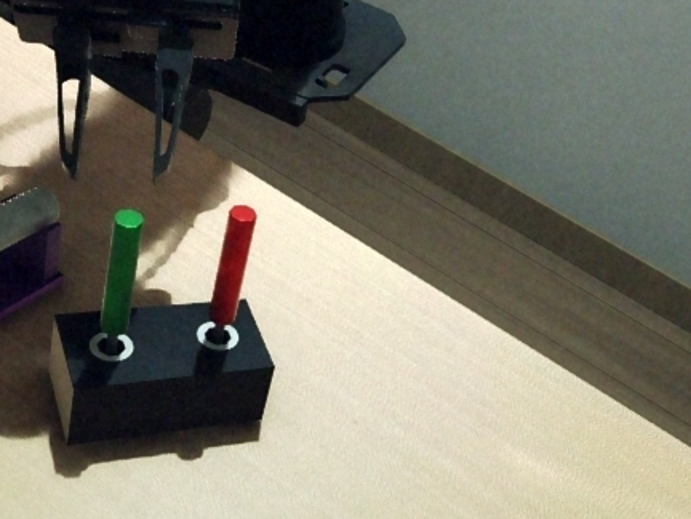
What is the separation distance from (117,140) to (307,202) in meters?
1.279

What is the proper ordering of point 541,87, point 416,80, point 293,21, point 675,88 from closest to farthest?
point 293,21, point 675,88, point 541,87, point 416,80

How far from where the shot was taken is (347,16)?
947mm

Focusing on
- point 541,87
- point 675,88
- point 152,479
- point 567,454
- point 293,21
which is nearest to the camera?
point 152,479

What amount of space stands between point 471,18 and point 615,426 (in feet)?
4.688

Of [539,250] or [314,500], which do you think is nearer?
[314,500]

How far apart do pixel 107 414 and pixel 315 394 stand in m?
0.115

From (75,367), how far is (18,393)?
0.163 feet

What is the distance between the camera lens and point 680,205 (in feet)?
6.280

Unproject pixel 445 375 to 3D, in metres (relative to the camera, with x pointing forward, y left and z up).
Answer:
(0.662, -0.055, -0.064)

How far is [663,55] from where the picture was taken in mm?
1823

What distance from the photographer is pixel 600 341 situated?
6.304 feet

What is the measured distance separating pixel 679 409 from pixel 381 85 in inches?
30.84

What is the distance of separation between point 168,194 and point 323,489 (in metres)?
0.235

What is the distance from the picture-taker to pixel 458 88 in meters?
2.072

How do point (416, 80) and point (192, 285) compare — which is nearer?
point (192, 285)

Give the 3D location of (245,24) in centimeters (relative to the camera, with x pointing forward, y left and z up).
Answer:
(89.0, 7.4, 17.4)

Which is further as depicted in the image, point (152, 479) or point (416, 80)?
point (416, 80)

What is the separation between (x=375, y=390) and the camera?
642mm

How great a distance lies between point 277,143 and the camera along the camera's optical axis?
2163 millimetres

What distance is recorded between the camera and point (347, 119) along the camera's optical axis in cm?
222.8

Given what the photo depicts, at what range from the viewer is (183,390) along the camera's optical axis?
0.571m

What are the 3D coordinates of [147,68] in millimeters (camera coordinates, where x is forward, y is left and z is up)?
(964, 158, 153)
